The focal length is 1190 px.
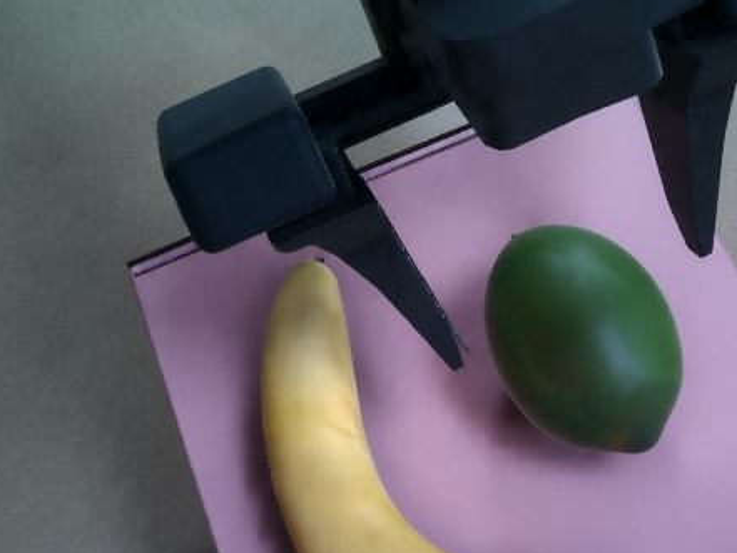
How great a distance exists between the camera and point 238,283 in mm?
446

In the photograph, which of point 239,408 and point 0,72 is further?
point 0,72

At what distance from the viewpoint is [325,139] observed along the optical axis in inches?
11.99

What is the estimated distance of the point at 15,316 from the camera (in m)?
0.596

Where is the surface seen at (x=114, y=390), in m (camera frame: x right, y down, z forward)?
(-0.119, 0.053, 0.567)

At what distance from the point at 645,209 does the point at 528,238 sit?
0.074 metres

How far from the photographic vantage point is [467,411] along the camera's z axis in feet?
1.327

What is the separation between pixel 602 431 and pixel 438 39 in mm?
153

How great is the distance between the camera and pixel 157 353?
438 mm

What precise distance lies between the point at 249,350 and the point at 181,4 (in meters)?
0.309

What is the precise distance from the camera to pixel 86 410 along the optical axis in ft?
1.851

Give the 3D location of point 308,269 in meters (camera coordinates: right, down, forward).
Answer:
(-0.021, -0.002, 0.413)

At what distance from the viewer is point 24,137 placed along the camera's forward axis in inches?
25.60

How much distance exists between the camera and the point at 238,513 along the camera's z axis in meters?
0.402

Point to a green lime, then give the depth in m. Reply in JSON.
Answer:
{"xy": [592, 313], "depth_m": 0.349}

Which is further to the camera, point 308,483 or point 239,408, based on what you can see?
point 239,408

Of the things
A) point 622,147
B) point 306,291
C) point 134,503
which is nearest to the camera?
point 306,291

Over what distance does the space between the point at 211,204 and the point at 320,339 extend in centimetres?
10.6
